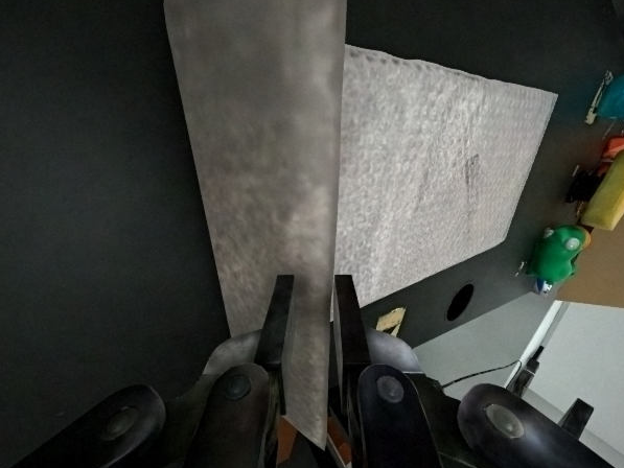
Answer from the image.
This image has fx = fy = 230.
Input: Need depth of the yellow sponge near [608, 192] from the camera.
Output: 40.9 cm
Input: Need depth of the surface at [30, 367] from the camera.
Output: 11.8 cm
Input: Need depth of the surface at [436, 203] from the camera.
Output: 23.5 cm
